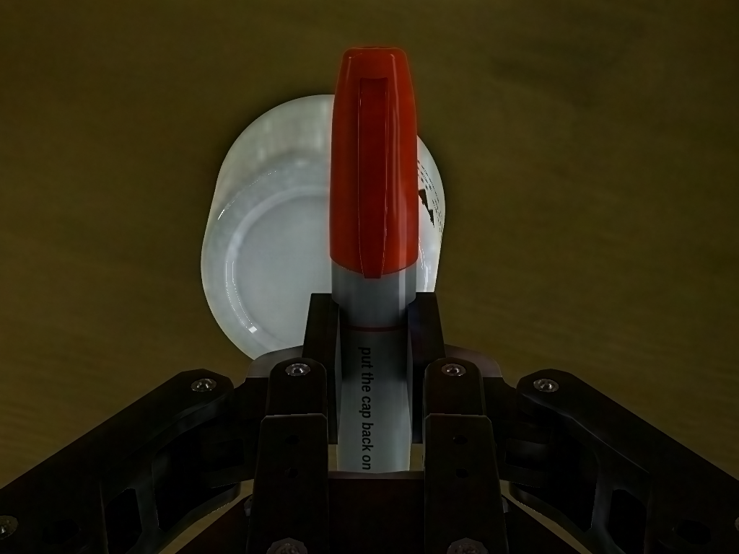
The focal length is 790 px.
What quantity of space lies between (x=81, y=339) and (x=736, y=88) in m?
0.29

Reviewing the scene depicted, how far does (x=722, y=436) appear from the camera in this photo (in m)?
0.36

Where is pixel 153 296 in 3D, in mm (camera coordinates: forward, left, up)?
(343, 93, -8)

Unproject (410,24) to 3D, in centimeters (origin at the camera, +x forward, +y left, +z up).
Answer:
(30.9, -1.6, 9.8)

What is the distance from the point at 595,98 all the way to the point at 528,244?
0.07 metres

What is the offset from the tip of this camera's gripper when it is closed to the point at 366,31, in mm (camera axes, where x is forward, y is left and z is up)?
(99, 2, 109)

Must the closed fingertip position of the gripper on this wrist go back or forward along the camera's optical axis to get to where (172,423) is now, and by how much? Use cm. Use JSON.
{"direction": "back", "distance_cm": 6.3}

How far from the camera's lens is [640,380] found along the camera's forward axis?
0.36 meters

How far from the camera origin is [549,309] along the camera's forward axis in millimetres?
346

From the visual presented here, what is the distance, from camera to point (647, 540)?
0.12m

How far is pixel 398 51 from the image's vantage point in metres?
0.18

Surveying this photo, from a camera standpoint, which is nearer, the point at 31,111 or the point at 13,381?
the point at 31,111

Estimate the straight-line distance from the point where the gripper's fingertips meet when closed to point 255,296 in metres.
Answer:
0.06

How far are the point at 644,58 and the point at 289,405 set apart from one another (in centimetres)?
23.1

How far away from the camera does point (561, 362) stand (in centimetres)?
35.4

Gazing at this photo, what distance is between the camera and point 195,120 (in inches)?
12.60

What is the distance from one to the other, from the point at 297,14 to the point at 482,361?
184mm

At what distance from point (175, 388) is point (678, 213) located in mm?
248

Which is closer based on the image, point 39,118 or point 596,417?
point 596,417

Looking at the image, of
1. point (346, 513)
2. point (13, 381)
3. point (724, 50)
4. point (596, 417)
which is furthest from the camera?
point (13, 381)

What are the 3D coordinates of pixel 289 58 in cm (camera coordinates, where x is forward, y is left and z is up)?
(31.3, 3.1, 8.6)

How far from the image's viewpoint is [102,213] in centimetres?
33.2

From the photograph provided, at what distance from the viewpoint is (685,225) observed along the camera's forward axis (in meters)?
0.33

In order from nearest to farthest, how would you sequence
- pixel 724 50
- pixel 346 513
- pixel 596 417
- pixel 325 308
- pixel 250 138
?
pixel 346 513, pixel 596 417, pixel 325 308, pixel 250 138, pixel 724 50

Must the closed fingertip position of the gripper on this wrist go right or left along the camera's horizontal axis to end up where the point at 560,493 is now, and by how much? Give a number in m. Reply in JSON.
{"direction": "right", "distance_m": 0.038}

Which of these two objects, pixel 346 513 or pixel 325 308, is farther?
pixel 325 308

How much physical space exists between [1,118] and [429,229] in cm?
18.8
